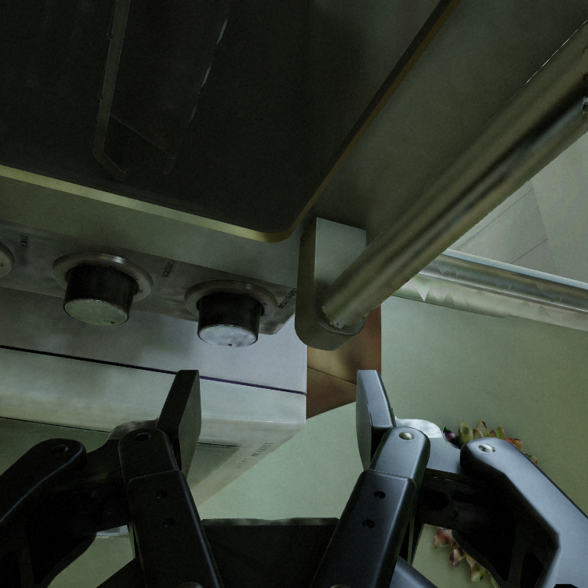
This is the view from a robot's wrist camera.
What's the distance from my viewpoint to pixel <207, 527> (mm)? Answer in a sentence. The camera is separated from pixel <207, 527> by 126 mm.
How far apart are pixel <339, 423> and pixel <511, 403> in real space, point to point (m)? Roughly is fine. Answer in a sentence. Measured point to point, pixel <339, 423> and pixel <511, 403> are 0.40 m apart.
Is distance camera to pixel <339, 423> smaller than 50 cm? nope
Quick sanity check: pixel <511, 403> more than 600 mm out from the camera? yep
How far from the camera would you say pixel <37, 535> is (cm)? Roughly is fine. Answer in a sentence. Pixel <37, 535> sits 15 cm from the camera.
